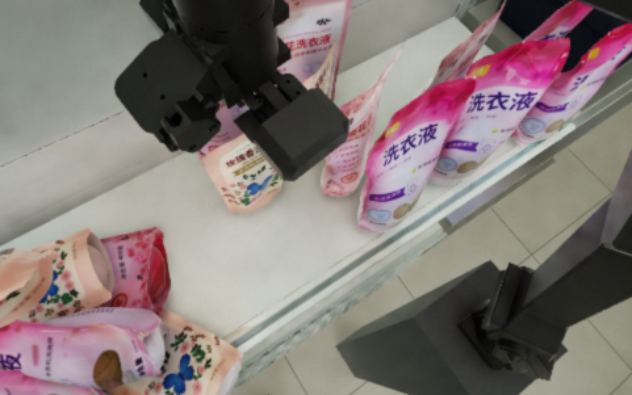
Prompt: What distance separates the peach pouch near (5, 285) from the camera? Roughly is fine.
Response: 16 cm

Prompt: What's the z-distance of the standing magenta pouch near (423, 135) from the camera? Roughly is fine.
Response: 41 cm

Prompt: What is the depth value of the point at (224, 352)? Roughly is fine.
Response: 43 cm

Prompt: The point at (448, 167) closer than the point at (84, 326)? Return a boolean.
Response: false

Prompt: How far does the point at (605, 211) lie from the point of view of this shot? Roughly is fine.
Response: 21 cm

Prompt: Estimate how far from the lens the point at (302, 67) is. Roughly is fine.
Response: 50 cm

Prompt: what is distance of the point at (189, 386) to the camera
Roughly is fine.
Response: 40 cm

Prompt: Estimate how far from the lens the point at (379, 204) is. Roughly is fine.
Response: 45 cm

